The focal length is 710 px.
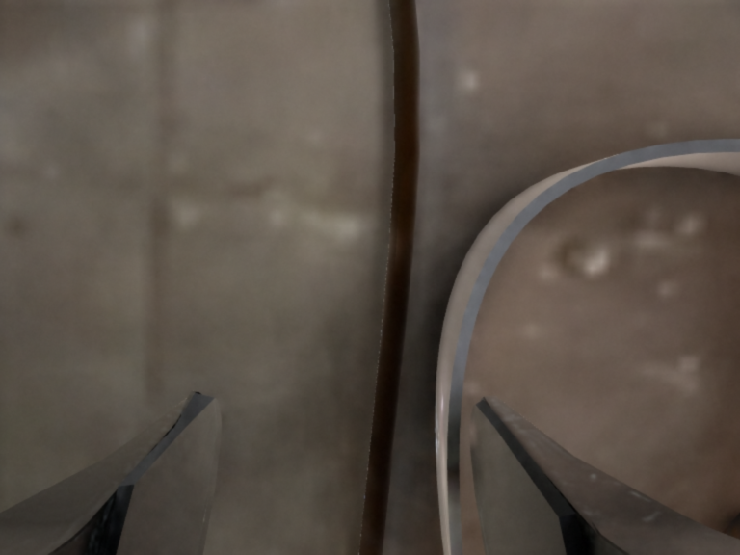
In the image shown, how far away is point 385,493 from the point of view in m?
0.184

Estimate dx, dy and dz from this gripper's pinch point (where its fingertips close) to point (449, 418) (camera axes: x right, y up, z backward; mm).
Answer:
(23, -8, -11)

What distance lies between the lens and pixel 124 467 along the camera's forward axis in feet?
0.331

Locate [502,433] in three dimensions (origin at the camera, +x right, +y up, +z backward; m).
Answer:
(0.022, -0.026, -0.118)

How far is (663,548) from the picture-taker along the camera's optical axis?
0.243 feet

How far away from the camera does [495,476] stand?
0.123 metres

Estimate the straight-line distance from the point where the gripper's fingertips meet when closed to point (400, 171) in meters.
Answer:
0.057

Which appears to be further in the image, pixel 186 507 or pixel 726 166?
pixel 726 166

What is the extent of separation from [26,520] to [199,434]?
0.150 ft

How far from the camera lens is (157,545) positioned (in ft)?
0.336

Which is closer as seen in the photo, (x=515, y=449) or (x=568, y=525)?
(x=568, y=525)

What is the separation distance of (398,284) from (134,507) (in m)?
0.095

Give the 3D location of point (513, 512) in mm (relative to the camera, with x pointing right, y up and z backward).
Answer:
(22, -37, -111)

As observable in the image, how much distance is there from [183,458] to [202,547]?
0.027m

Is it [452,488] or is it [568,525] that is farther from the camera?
[452,488]

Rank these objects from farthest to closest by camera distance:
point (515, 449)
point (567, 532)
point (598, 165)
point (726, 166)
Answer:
point (726, 166) → point (598, 165) → point (515, 449) → point (567, 532)

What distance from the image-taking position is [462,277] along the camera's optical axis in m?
0.168

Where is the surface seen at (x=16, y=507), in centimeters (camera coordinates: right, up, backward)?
(-4.3, -2.8, -8.7)

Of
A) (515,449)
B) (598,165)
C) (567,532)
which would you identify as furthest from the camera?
(598,165)

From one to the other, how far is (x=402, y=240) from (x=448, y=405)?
0.042 metres

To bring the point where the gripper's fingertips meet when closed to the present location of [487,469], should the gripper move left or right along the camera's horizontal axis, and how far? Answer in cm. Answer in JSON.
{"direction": "right", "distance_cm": 2.7}

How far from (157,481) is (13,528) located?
2.3cm

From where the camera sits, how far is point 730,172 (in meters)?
0.171

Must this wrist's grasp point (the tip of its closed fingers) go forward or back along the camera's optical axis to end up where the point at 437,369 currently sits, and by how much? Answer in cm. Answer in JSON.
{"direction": "forward", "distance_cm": 4.0}

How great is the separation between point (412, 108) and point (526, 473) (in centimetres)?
9.5

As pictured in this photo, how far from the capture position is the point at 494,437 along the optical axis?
12.2cm

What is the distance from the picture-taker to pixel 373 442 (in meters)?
0.182
